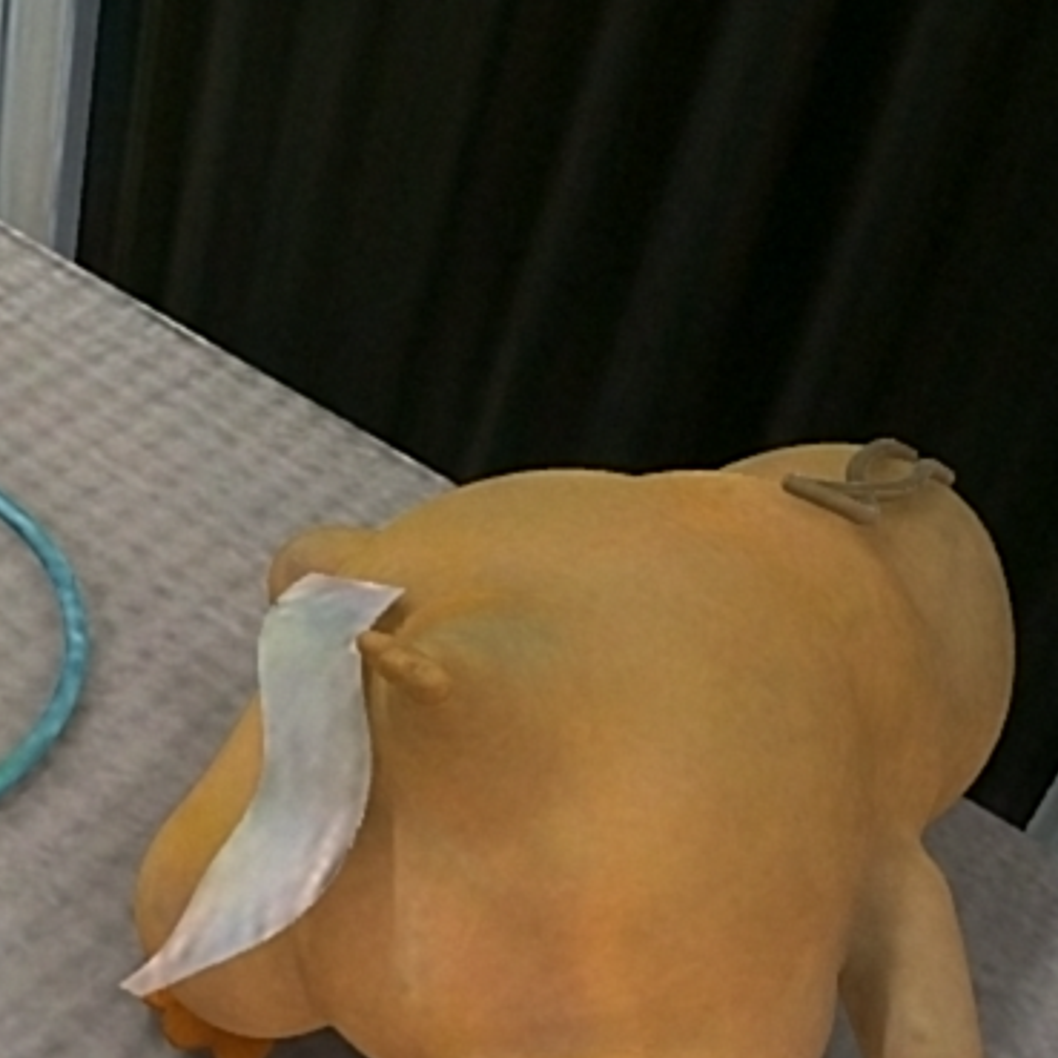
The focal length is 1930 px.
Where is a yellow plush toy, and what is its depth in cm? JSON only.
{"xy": [749, 718], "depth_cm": 31.4}
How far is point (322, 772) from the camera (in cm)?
30.3
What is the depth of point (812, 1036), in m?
0.33
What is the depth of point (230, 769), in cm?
34.4
